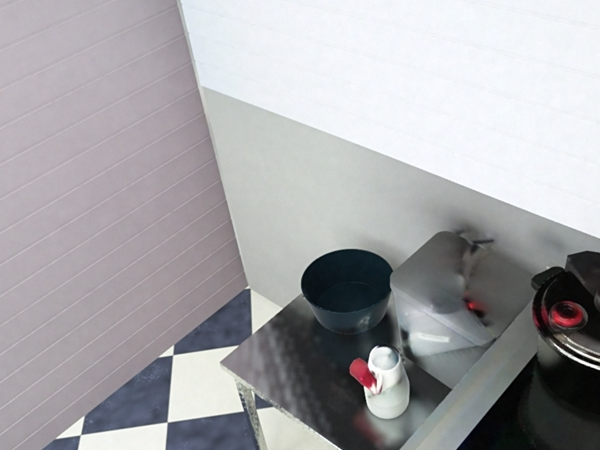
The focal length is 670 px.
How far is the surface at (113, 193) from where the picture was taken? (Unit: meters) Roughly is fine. Roughly 2.3 meters
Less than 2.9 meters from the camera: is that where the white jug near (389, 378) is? Yes
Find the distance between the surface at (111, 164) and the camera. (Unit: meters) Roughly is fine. Roughly 2.3 meters
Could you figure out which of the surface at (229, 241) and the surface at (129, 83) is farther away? The surface at (229, 241)
